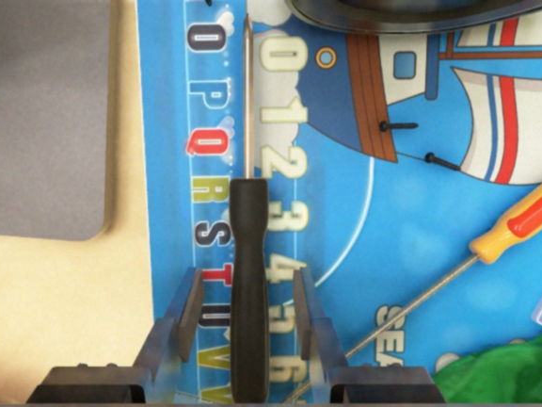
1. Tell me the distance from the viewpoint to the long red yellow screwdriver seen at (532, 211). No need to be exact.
17 centimetres.
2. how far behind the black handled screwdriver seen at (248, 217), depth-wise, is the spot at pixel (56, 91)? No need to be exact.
23 centimetres.
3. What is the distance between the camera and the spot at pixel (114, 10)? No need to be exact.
40 centimetres.
